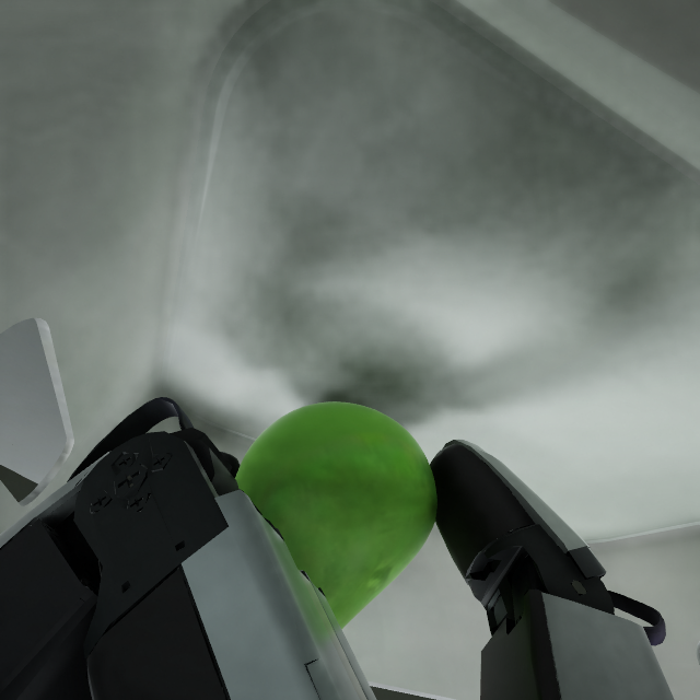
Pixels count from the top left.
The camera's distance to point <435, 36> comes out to 6.7 centimetres.
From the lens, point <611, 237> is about 8.9 centimetres away.
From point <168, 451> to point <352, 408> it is 7.8 centimetres.
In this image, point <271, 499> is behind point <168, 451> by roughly 5.4 centimetres.
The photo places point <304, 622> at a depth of 3.5 centimetres.
